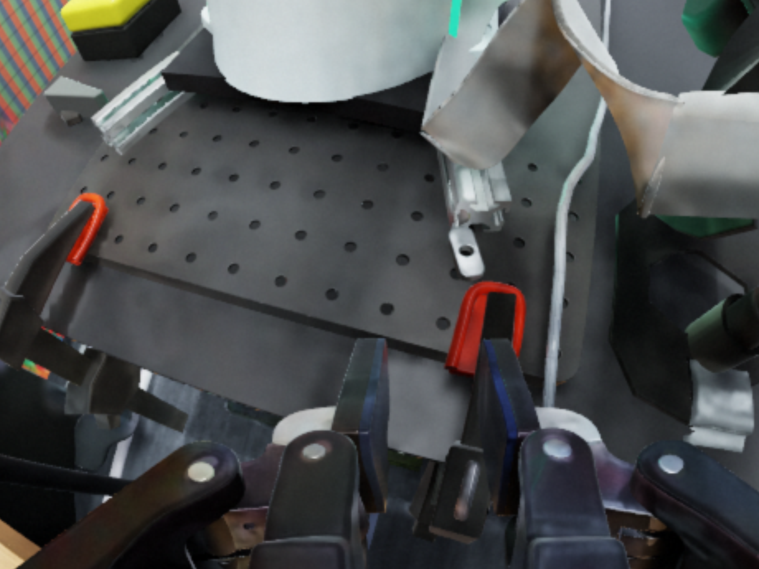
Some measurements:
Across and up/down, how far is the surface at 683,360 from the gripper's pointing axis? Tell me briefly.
You'd move 0.13 metres right and 0.05 metres down.

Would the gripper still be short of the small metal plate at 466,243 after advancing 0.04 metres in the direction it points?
Yes.

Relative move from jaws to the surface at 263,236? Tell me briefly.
Approximately 0.08 metres left, 0.01 metres up and 0.11 metres forward.

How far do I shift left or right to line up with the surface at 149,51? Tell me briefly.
Best guess: 0.23 metres left.

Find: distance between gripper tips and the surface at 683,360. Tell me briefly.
The surface at 683,360 is 0.16 metres away.

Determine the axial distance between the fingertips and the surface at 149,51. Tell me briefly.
0.26 metres.

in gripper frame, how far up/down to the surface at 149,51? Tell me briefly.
Move the gripper 0.14 metres up.

